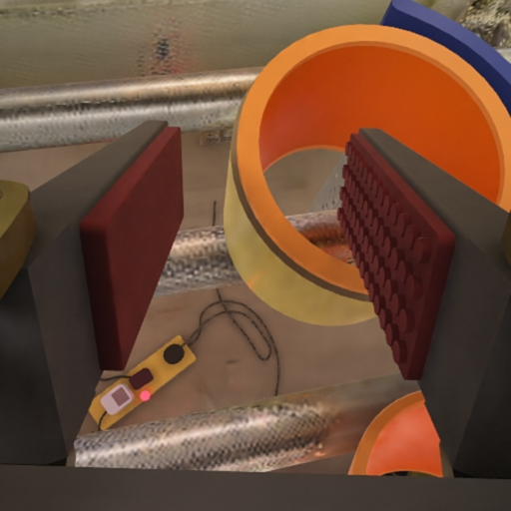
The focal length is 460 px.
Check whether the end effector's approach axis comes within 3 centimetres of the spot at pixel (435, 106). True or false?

False.

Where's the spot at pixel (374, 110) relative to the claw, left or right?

Right.

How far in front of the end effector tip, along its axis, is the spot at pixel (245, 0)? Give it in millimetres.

139 millimetres.

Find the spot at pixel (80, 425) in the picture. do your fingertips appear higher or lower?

Higher.

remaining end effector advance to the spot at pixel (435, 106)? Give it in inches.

1.9 inches.

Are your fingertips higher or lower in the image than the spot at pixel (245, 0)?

Lower.

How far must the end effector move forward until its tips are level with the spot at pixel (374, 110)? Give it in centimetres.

6.4 centimetres.

